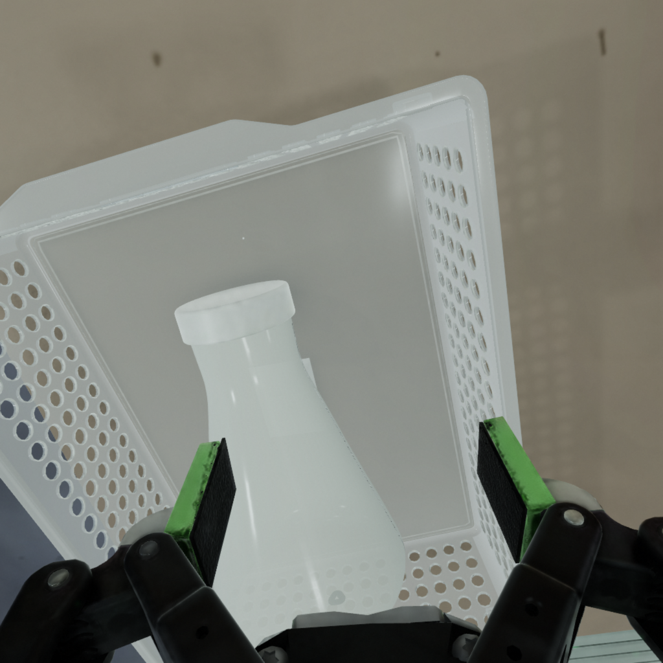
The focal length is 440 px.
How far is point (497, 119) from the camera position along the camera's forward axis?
19.8 cm

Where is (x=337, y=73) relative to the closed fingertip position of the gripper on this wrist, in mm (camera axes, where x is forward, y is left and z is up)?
(28, 4, 148)

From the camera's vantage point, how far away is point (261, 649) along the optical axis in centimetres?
8.6

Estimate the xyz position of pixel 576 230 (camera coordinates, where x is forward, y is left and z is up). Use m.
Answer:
(0.221, -0.123, 0.051)

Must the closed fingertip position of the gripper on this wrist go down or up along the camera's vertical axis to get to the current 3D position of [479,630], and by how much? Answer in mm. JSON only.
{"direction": "down", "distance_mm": 22}

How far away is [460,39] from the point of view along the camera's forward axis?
185 millimetres

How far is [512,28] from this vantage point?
7.22 inches

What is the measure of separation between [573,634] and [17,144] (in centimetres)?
26.8

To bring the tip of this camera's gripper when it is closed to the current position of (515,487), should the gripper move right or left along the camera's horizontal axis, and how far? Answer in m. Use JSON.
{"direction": "right", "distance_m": 0.041}

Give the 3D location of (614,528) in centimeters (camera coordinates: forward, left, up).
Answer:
(10.4, -6.7, -4.7)

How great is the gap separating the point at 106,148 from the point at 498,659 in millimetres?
228

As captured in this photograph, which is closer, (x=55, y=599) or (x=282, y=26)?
(x=55, y=599)

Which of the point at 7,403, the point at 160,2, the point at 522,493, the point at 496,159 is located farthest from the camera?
the point at 7,403

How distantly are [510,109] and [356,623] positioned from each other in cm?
20.6

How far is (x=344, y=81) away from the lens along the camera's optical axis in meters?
0.190

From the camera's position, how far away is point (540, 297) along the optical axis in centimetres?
23.6

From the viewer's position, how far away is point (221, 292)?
0.218m

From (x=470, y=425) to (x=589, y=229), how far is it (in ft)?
0.389

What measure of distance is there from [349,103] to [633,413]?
9.65 inches

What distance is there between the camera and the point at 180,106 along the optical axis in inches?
7.60

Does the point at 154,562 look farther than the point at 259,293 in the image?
No

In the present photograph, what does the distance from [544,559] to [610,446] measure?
0.233 m

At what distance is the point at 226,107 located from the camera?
0.194m

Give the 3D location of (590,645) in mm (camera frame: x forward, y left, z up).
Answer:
(632, -373, -451)

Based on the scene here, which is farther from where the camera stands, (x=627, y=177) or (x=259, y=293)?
(x=627, y=177)

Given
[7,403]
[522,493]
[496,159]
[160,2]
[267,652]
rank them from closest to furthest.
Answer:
1. [267,652]
2. [522,493]
3. [160,2]
4. [496,159]
5. [7,403]

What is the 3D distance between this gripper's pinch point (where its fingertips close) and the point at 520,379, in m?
0.143
